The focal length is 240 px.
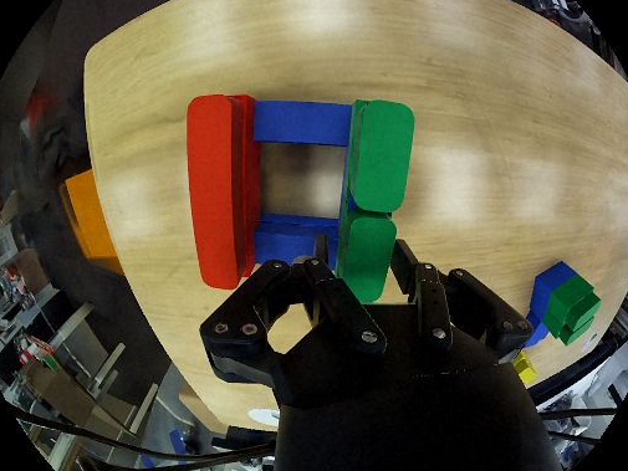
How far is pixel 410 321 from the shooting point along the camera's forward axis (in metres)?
0.085

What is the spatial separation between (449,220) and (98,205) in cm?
168.0

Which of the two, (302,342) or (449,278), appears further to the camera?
(449,278)

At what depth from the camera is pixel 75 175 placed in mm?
976

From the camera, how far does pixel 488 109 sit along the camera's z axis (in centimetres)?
16.2

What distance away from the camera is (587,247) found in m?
0.210

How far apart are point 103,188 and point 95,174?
0.023 m

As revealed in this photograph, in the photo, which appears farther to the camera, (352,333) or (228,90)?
(228,90)

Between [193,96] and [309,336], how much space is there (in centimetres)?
21.1

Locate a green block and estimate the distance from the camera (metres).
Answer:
(387, 178), 0.121 metres

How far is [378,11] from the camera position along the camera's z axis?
0.135m

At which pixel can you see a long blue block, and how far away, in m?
[326, 118], 0.143 m

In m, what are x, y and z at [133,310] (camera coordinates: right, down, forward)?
(-1.338, 0.554, 1.386)

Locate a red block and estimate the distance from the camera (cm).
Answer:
(226, 159), 12.0 cm

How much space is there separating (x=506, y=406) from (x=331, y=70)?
0.213 meters

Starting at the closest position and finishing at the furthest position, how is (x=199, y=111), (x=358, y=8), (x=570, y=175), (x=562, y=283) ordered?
(x=199, y=111) → (x=358, y=8) → (x=570, y=175) → (x=562, y=283)

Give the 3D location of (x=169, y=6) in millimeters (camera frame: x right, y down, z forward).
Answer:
(-141, -223, 128)

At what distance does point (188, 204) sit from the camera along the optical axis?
213mm

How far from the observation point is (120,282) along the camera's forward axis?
128.7 cm

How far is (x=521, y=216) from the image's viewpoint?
20.1cm
